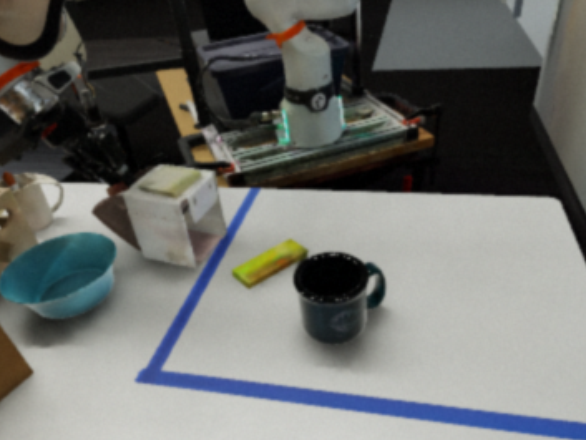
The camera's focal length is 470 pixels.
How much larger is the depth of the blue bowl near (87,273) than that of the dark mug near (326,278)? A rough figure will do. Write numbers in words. six inches
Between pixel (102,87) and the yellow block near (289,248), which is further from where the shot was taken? pixel (102,87)
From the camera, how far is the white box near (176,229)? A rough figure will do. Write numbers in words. thirty-one inches
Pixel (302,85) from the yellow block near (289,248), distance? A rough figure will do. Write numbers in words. eighteen inches
